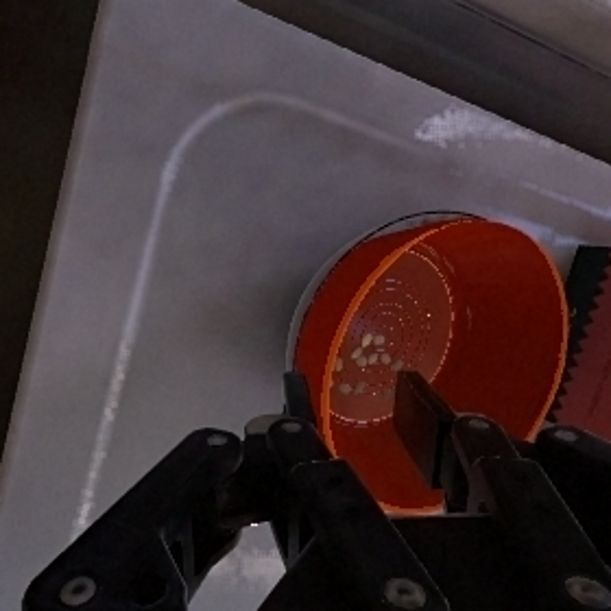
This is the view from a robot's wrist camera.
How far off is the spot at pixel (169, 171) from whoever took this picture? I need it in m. 0.213 meters.
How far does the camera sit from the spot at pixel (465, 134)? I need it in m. 0.260 meters.
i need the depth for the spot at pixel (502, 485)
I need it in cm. 9.6 centimeters.
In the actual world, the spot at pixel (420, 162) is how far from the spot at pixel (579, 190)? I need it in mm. 98 millimeters.
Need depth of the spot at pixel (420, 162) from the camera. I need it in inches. 10.0 inches.
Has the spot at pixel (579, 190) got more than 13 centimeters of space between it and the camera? Yes.
